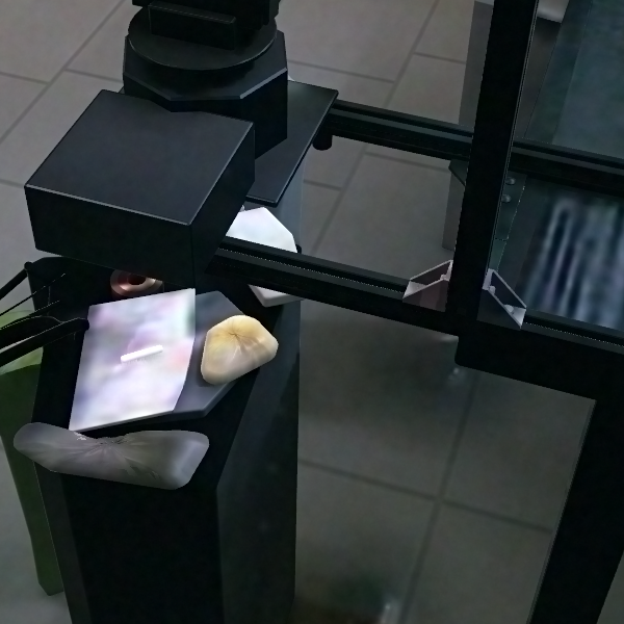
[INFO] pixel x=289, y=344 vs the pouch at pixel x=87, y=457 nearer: the pouch at pixel x=87, y=457
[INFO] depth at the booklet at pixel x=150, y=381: 90 centimeters
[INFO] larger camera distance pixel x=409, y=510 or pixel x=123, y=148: pixel x=409, y=510
